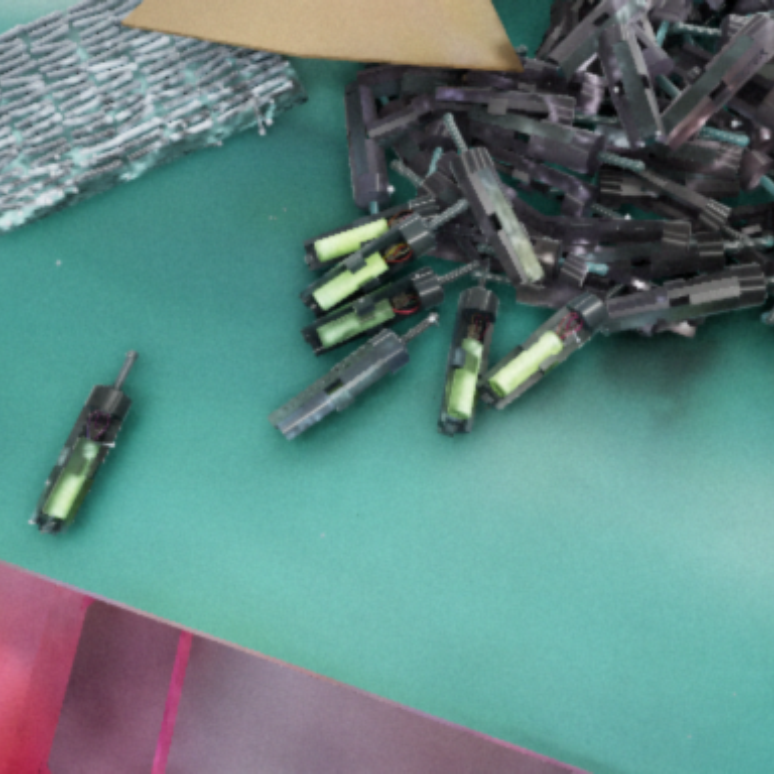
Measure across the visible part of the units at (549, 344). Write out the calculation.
Physical span ≈ 10.0 cm
Edges: (479, 402), (601, 302)
Span in pixels = √((601 − 479)² + (402 − 302)²) = 158 px
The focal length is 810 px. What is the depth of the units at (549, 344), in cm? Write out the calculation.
Depth = focal length × physical span ÷ span in pixels = 810 × 10.0 ÷ 158 = 51.3 cm
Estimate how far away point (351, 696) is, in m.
1.16
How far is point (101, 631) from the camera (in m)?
1.23
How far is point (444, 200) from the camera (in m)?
0.55
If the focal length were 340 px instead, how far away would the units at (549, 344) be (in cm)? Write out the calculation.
Depth = focal length × physical span ÷ span in pixels = 340 × 10.0 ÷ 158 = 21.5 cm
